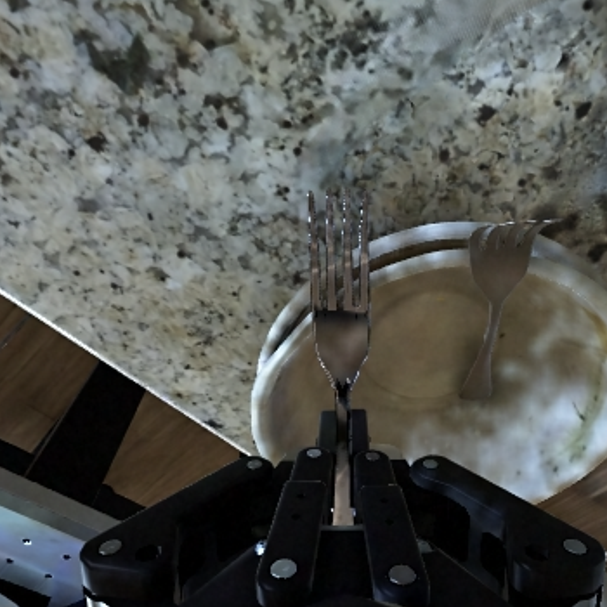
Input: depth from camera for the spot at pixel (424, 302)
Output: roughly 29.4 centimetres
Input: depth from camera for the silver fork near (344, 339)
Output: roughly 20.2 centimetres
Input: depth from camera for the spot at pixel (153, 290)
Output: roughly 32.4 centimetres
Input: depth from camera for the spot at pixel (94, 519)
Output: roughly 50.5 centimetres
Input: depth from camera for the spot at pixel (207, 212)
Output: roughly 29.7 centimetres
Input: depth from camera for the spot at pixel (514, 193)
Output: roughly 28.1 centimetres
